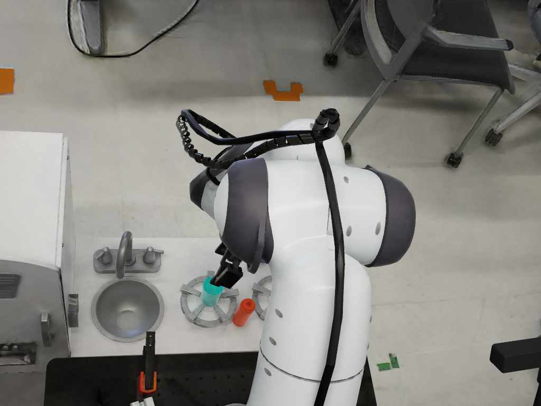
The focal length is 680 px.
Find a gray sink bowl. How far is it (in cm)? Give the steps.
Location: (123, 321)
Endpoints: (90, 309), (164, 309)
Size in pixels = 164 - 90 = 74 px
Actual size: about 16.4 cm
Depth = focal length * actual size / size in pixels = 680 * 16.4 / 74 = 150.7 cm
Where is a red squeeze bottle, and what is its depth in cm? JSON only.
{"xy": [237, 319], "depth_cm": 156.4}
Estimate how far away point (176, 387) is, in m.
1.212
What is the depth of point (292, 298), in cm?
65.0
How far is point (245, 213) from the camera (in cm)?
68.1
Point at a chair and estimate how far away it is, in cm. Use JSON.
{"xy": [532, 104], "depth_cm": 270.5}
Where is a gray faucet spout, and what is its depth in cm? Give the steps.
Location: (128, 237)
Endpoints: (121, 278), (128, 231)
Size in pixels = sqrt((128 - 121)^2 + (278 - 231)^2) = 48 px
Actual size: about 10.5 cm
Depth = focal length * actual size / size in pixels = 680 * 10.5 / 48 = 148.8 cm
